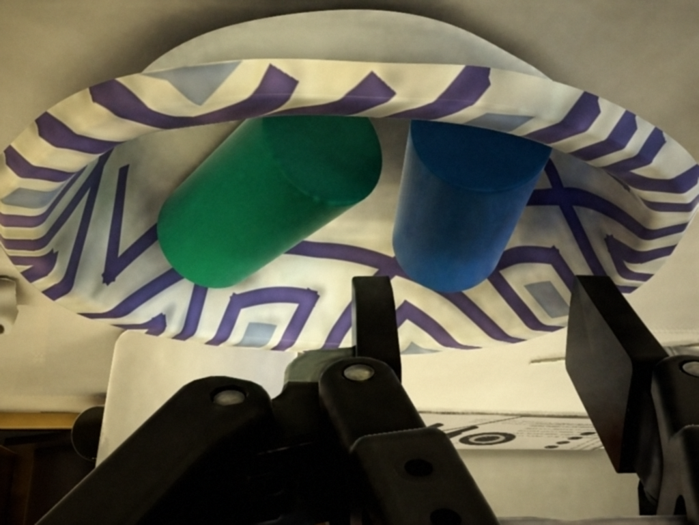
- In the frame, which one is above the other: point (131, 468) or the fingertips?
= the fingertips
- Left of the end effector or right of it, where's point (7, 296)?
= left
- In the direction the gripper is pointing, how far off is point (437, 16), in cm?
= 1.8
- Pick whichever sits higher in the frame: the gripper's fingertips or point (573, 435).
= the gripper's fingertips
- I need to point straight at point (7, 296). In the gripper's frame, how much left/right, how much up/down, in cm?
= 14.6 to the left; 5.0 down
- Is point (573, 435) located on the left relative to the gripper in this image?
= nope
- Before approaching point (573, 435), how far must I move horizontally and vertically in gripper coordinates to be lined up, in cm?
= 13.5 to the right; 26.1 down
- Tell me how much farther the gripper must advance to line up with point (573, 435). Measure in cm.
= 33.8
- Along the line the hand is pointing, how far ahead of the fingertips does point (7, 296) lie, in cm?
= 11.8
